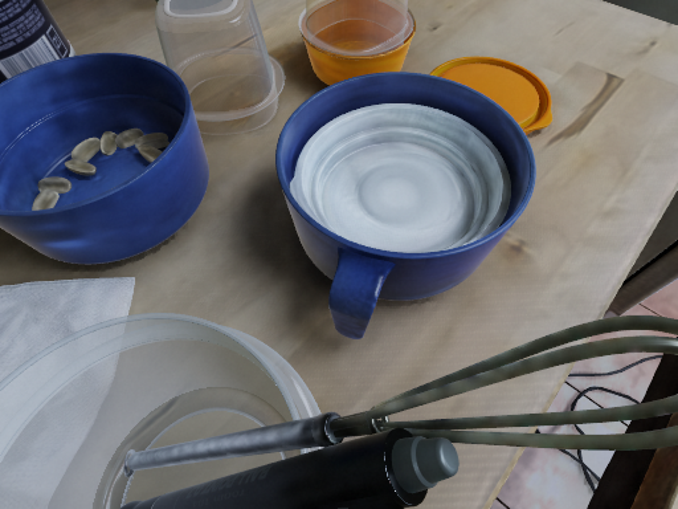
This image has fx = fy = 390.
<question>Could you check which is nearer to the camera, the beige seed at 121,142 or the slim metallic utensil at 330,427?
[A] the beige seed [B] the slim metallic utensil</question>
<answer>B</answer>
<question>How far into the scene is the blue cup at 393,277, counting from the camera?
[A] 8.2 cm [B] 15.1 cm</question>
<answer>B</answer>
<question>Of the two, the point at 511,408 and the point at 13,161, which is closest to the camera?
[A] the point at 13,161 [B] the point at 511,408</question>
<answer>B</answer>
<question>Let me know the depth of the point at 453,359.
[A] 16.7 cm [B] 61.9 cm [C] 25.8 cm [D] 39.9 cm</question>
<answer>A</answer>
